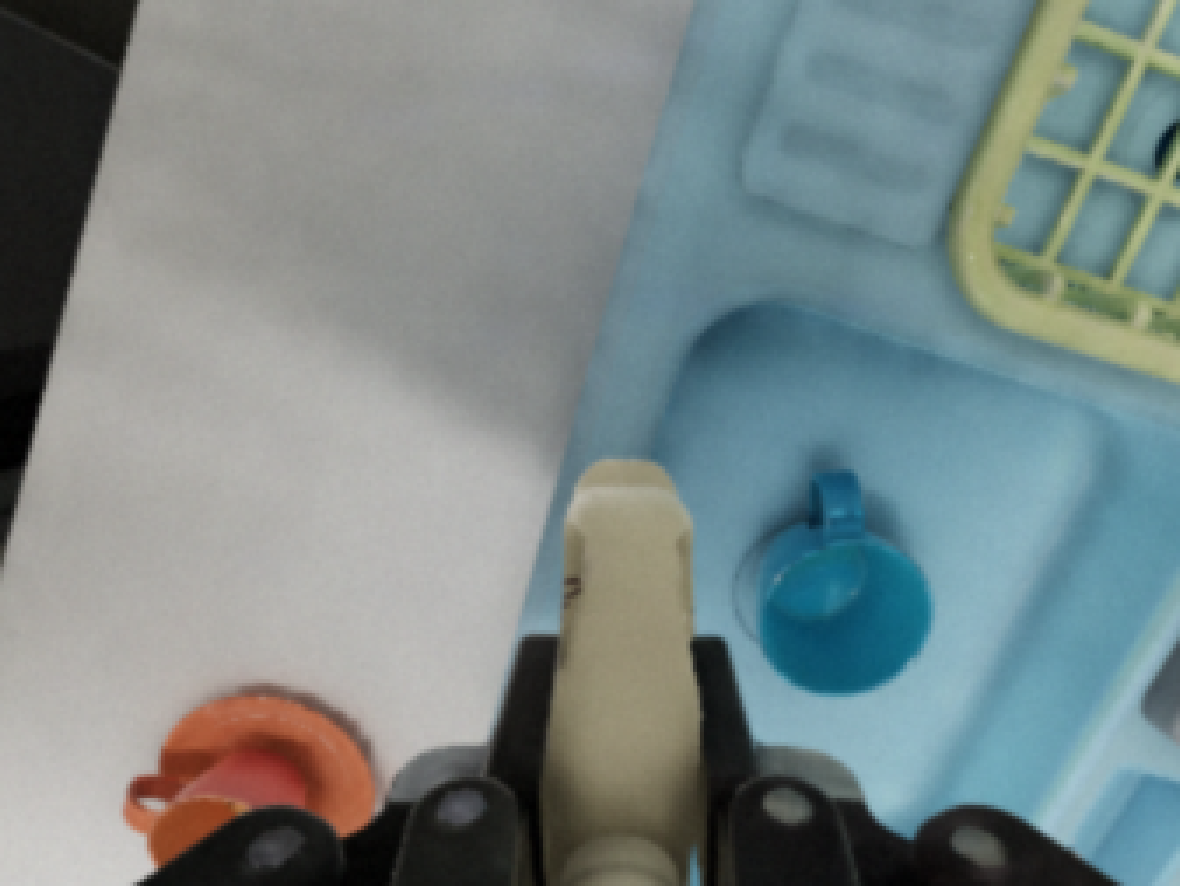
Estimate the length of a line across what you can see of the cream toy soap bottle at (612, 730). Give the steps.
True size ~ 1.9 cm
Edges: (549, 730), (700, 730)
Size in pixels = 700 - 549 = 151 px
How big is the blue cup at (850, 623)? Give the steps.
True size ~ 6.4 cm
Edges: (784, 528), (890, 682)
Size in pixels = sqrt((890 - 784)**2 + (682 - 528)**2) = 187 px
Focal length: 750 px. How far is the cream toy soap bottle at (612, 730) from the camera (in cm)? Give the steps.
Distance from the camera = focal length * true size / size in pixels = 750 * 1.9 / 151 = 9.4 cm
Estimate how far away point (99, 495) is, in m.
0.310
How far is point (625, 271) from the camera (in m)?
0.192
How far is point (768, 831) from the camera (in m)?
0.077
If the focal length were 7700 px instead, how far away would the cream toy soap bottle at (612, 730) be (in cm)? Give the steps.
Distance from the camera = focal length * true size / size in pixels = 7700 * 1.9 / 151 = 96.9 cm
